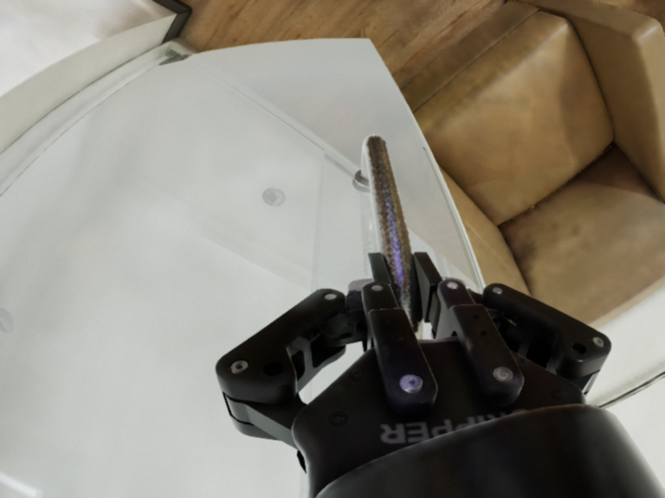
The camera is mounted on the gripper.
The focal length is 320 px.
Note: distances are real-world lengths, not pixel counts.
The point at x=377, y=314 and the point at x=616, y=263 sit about 102.1 centimeters from each other.
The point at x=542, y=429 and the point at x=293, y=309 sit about 8.9 centimeters from each other.
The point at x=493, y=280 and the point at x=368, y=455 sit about 88.2 centimeters from each other.
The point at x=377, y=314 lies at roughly 9.9 centimeters from the camera.
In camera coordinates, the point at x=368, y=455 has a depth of 5.8 centimeters.
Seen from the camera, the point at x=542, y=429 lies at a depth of 3.3 centimeters.
